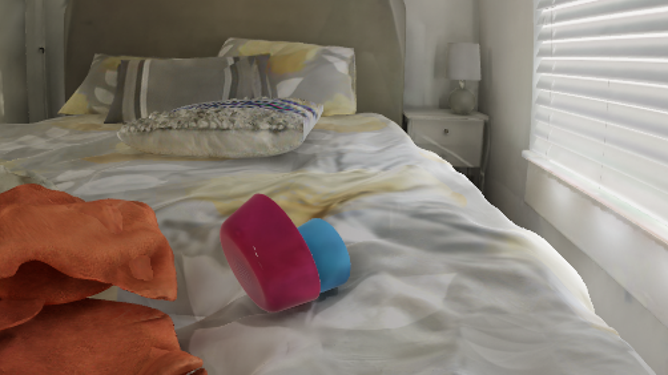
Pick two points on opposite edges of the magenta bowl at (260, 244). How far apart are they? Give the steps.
Actual span ≈ 10.6 cm
Opposite edges: (242, 204), (294, 307)
Span in the image = √((294 - 242)² + (307 - 204)²) = 115 px
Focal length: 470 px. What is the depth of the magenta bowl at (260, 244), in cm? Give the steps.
Depth = focal length · actual span / span in the image = 470 · 10.6 / 115 = 43.3 cm
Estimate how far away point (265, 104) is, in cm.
117.2
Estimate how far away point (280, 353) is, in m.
0.35
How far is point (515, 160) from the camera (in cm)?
171.0
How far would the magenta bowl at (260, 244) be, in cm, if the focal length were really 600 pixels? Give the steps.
Depth = focal length · actual span / span in the image = 600 · 10.6 / 115 = 55.3 cm
